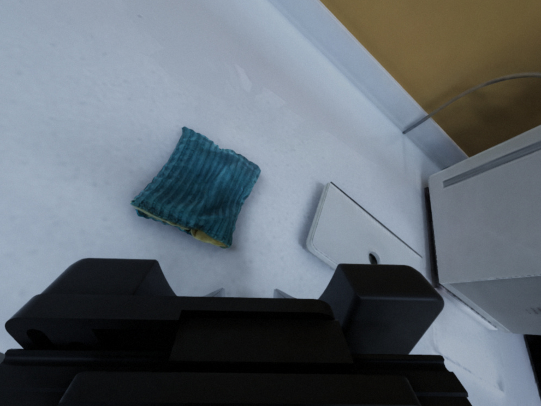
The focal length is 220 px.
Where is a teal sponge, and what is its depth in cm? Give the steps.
Position in the image: (183, 188)
Edges: (160, 170), (243, 204)
Span in pixels = sqrt((243 - 160)^2 + (204 - 170)^2) = 90 px
Real span ≈ 7.7 cm
Depth = focal length * real span / span in pixels = 220 * 7.7 / 90 = 18.8 cm
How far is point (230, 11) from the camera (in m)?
0.34
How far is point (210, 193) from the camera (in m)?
0.19
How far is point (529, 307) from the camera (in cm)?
28.9
